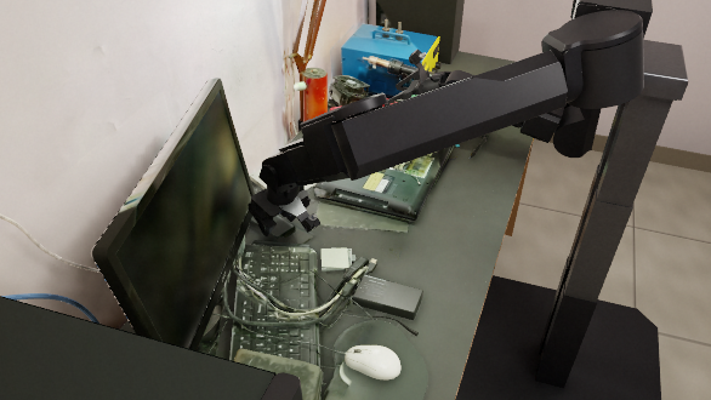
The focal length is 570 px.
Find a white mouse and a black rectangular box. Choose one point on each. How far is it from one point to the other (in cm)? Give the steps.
White mouse: pixel (369, 359), depth ≈ 97.4 cm
Black rectangular box: pixel (379, 291), depth ≈ 111.0 cm
Offset in the image plane ≈ 10.4 cm
Depth offset = 111.0 - 97.4 = 13.6 cm
Total distance = √(offset in the image plane² + depth offset²) = √(10.4² + 13.6²) = 17.1 cm
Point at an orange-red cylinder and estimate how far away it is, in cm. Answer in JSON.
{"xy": [319, 93], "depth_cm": 149.9}
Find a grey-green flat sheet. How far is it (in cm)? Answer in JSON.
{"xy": [353, 216], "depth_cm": 130.7}
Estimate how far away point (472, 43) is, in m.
2.809
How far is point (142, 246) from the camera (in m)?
0.788
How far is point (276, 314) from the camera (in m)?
1.051
